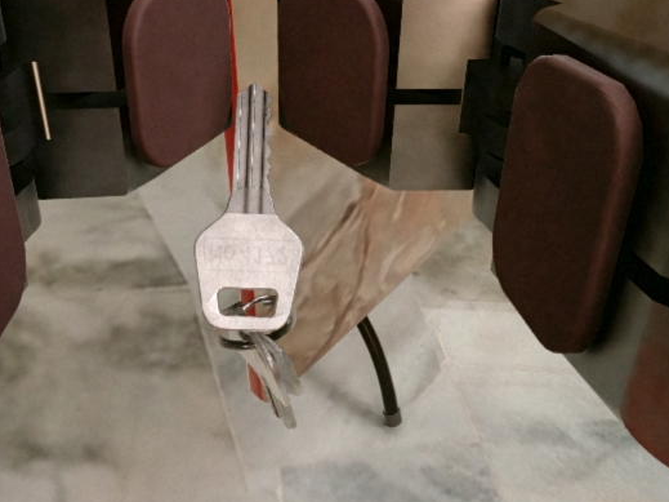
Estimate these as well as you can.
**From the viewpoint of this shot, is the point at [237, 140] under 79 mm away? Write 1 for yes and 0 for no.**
0

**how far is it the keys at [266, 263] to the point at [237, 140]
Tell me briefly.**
Roughly 26 mm in a straight line.

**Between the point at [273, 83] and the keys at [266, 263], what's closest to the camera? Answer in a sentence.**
The keys at [266, 263] are closest.

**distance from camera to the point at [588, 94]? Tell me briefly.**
Maybe 62 mm.

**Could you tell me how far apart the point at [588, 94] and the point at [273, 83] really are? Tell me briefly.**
About 382 mm.

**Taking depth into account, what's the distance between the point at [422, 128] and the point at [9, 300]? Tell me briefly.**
roughly 66 mm

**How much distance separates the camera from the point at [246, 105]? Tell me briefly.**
About 138 mm.

